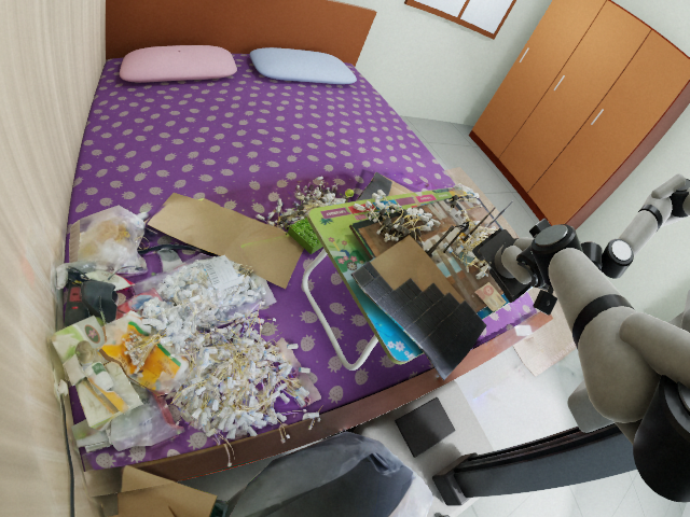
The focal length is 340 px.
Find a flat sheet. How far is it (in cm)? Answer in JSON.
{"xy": [450, 329], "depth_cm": 65.2}
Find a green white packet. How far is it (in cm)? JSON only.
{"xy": [84, 330], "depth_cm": 57.7}
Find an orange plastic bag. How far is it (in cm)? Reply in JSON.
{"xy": [155, 373], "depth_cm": 61.6}
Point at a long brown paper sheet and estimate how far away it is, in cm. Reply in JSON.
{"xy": [212, 236], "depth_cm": 92.2}
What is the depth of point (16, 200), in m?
0.45
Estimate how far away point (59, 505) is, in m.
0.33
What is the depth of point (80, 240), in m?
0.71
